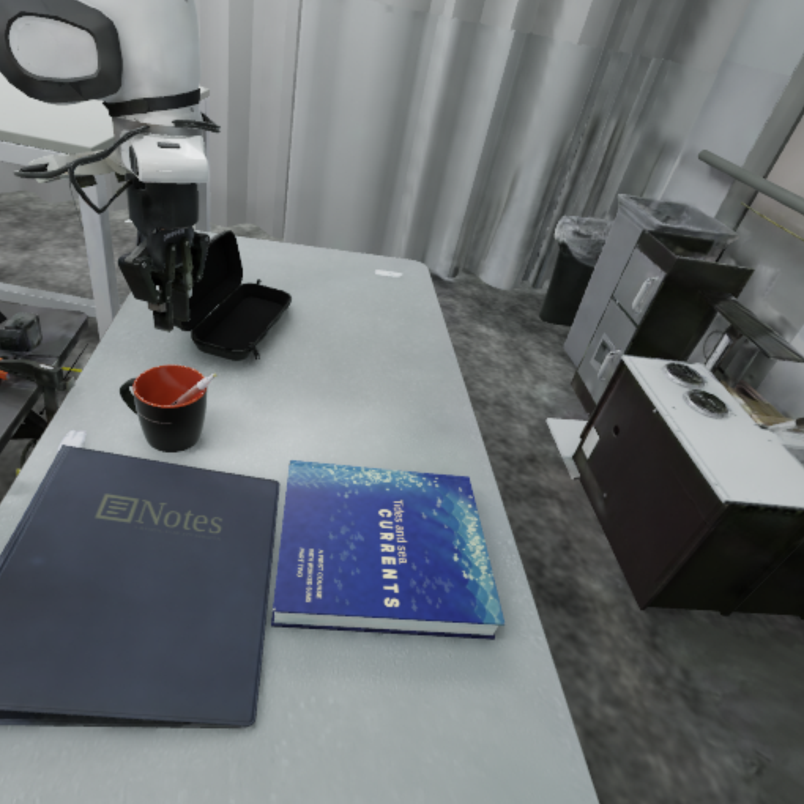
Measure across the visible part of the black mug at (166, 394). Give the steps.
Physical span ≈ 11.4 cm
Edge pixels: (153, 367), (192, 445)
Apparent span = √((192 - 153)² + (445 - 367)²) = 87 px
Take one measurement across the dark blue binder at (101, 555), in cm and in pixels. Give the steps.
Physical span ≈ 29.3 cm
Edge pixels: (84, 726), (112, 452)
Apparent span = √((112 - 84)² + (726 - 452)²) = 275 px
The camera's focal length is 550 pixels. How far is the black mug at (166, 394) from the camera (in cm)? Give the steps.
Distance = focal length · physical span / apparent span = 550 · 11.4 / 87 = 72.1 cm
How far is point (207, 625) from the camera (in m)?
0.541
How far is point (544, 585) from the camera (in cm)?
158.7
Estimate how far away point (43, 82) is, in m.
0.488
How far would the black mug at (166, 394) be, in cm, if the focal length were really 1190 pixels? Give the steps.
Distance = focal length · physical span / apparent span = 1190 · 11.4 / 87 = 155.9 cm
